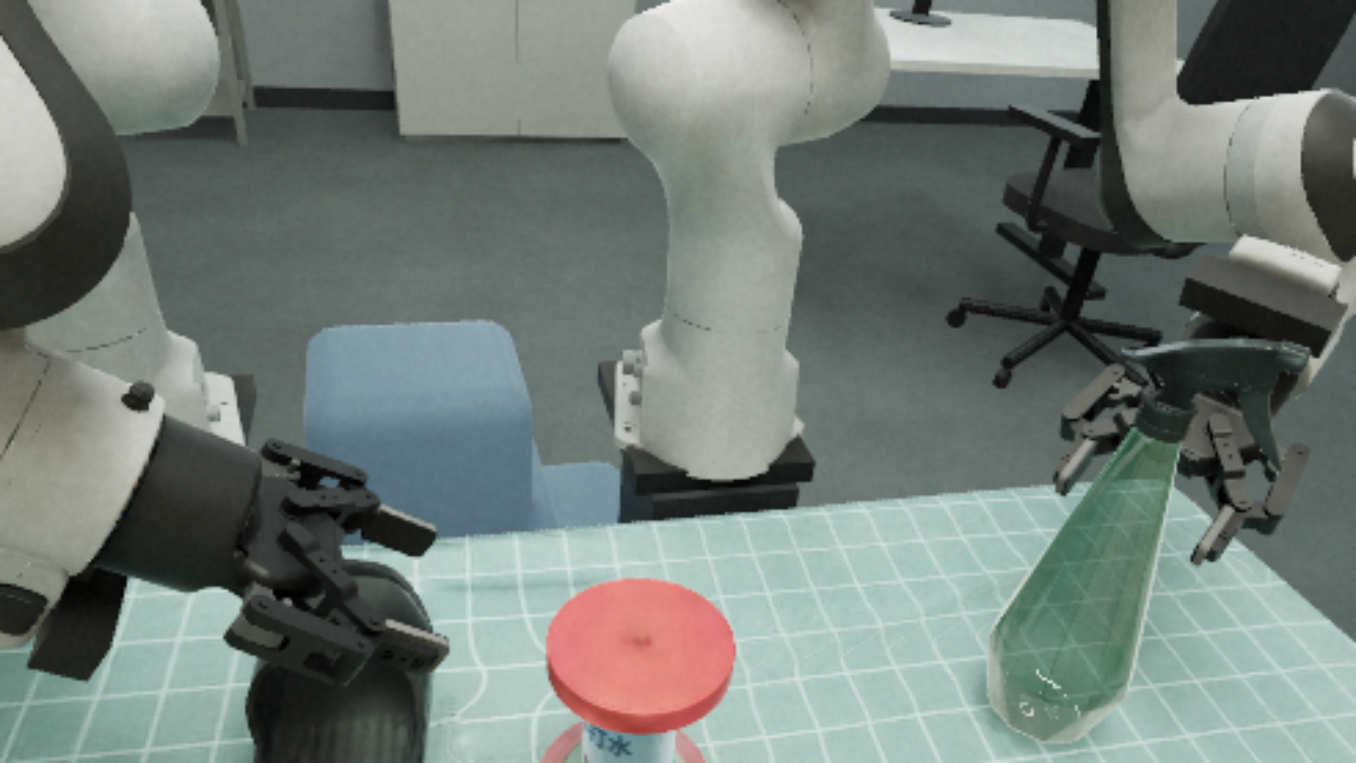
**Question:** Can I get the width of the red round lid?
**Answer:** Roughly 0.096 meters

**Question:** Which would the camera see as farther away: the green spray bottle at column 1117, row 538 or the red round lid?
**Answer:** The green spray bottle

